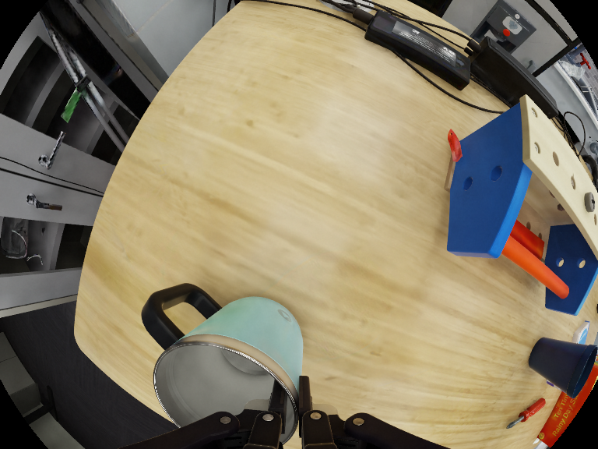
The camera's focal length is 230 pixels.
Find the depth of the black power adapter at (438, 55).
8.2 in
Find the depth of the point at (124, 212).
8.5 in
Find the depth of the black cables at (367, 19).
8.7 in
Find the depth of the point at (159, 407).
7.8 in
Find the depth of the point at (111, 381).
36.8 in
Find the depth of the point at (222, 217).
8.5 in
